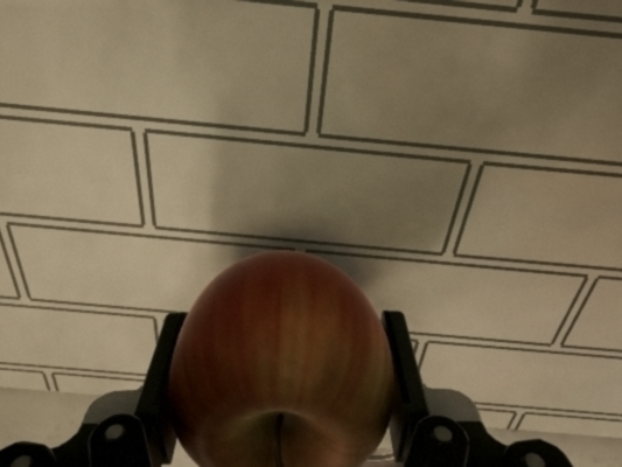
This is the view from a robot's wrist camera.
Checking the spot at (381,119) against the red apple seen at (243,357), the farther from the camera turns out to be the spot at (381,119).
Checking the spot at (95,374) against the spot at (442,126), the farther from the camera turns out to be the spot at (95,374).
Checking the spot at (181,123) against the spot at (349,394), the farther from the camera turns out to be the spot at (181,123).
Measured from the camera, the spot at (570,93) is 0.130 meters away.
The spot at (166,385) has a depth from the camera of 0.121 meters.
